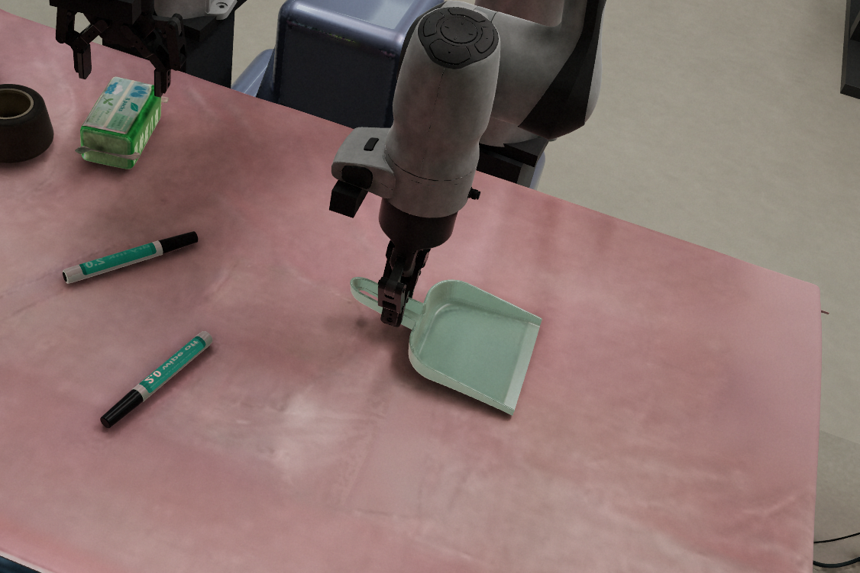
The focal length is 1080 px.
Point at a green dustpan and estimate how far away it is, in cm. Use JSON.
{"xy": [478, 342], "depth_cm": 116.2}
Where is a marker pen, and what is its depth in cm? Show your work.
Position in the image: (140, 252)
Edge pixels: (63, 277), (161, 247)
Size in pixels = √((161 − 63)² + (277 − 247)²) = 102 px
True size ≈ 11.1 cm
Depth = focal length × true size / size in pixels = 1080 × 11.1 / 102 = 117.5 cm
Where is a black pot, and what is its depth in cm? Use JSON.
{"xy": [17, 112], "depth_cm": 133.1}
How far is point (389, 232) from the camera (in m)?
1.040
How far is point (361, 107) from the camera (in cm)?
161.0
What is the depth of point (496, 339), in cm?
116.9
